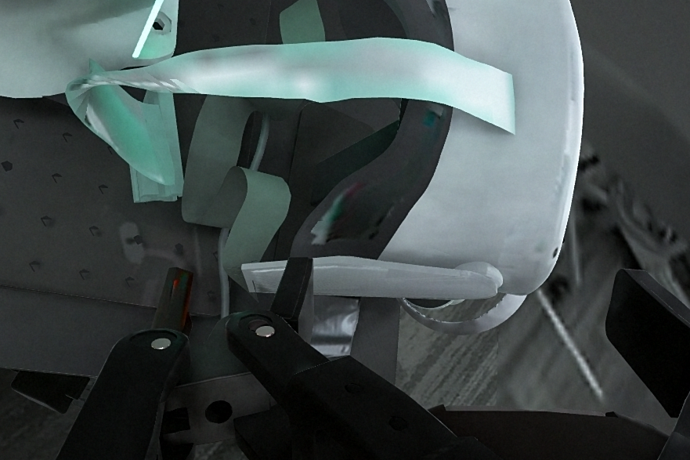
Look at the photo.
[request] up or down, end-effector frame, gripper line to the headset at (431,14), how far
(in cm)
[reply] 7 centimetres up.
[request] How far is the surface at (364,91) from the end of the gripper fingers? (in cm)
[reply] 9 centimetres.
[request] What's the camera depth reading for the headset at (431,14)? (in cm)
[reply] 26 centimetres.
